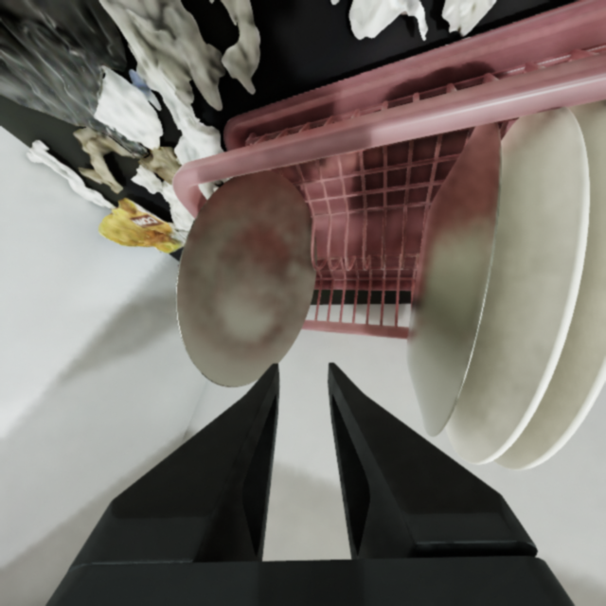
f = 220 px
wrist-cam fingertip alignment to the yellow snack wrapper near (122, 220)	11.7in left, 2.0in up.
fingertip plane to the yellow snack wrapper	12.0in.
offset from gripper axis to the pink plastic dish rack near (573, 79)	4.4in right, 4.9in up.
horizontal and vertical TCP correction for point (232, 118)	2.6in left, 6.0in up.
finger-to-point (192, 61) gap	10.1in.
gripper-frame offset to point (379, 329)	5.1in right, 4.5in down, 8.9in forward.
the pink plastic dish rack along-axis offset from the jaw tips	1.3in.
